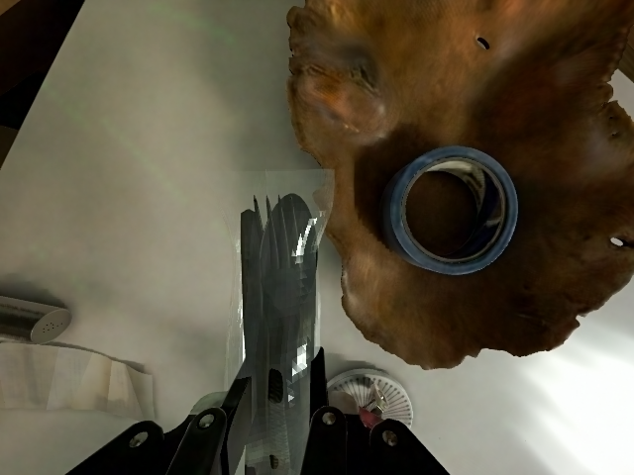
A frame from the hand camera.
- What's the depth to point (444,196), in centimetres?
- 18.6 cm.
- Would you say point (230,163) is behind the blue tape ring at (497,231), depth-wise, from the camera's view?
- Yes.
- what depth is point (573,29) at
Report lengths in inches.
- 5.6 in.
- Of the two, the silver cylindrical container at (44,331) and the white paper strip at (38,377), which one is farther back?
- The white paper strip.
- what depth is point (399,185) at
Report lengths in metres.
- 0.155 m.
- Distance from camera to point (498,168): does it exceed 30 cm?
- No.
